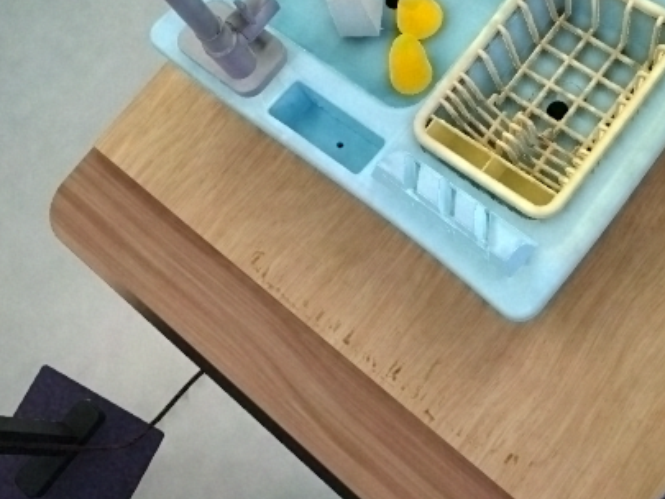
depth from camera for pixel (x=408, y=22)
The camera is 0.699 m from pixel (x=408, y=22).
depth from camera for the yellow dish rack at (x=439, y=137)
The camera is 0.647 m from the yellow dish rack at (x=439, y=137).
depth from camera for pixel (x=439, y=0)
The camera is 0.720 m from pixel (x=439, y=0).
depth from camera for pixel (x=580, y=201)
The camera is 0.588 m from pixel (x=580, y=201).
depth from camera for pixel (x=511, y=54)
The camera is 0.659 m from pixel (x=511, y=54).
